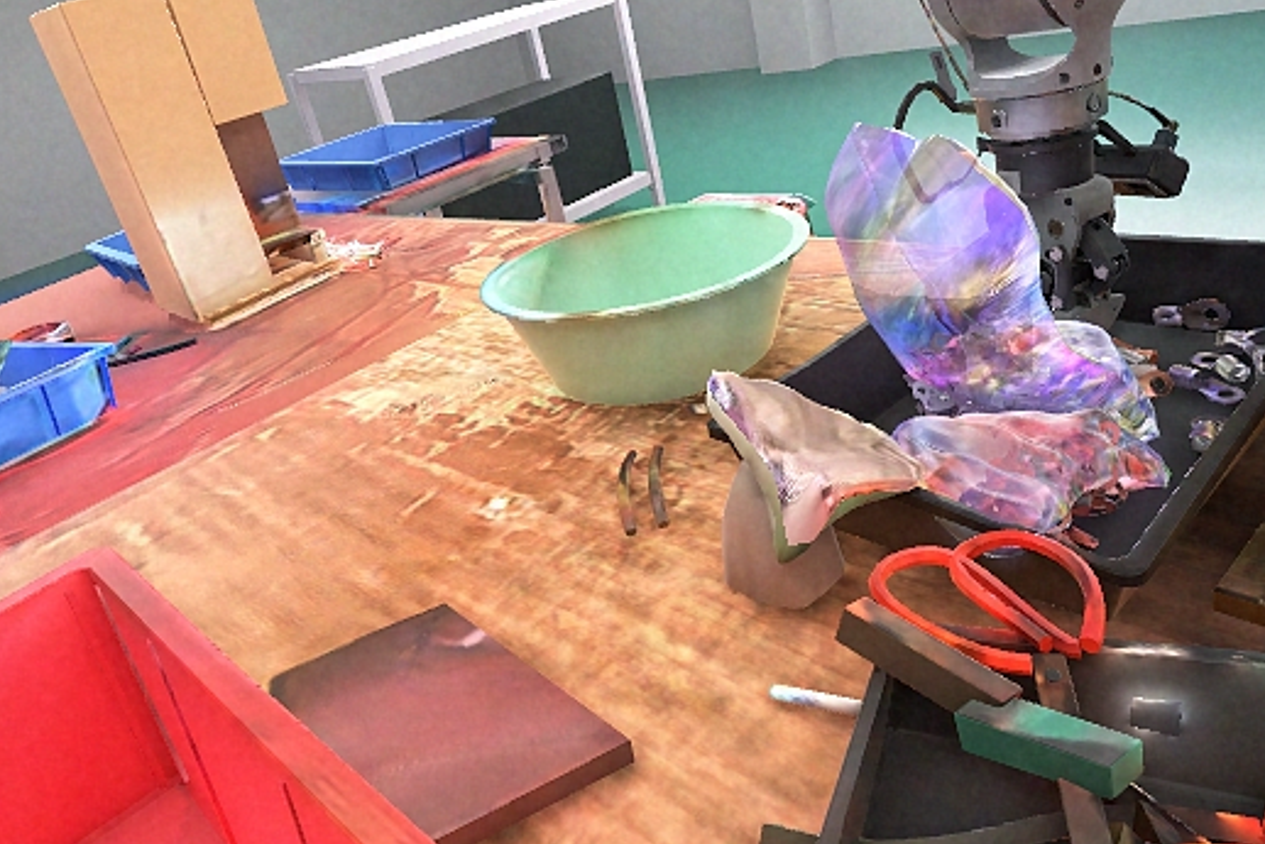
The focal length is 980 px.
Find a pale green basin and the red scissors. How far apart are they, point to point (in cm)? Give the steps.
Pale green basin: at (674, 292), depth ≈ 93.4 cm
Red scissors: at (982, 583), depth ≈ 40.7 cm
Offset across the image ≈ 17.0 cm
Depth offset = 93.4 − 40.7 = 52.7 cm
Distance = √(offset across the image² + depth offset²) = √(17.0² + 52.7²) = 55.4 cm
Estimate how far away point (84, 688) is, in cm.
45.9
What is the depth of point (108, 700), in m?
0.47
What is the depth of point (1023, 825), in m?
0.33
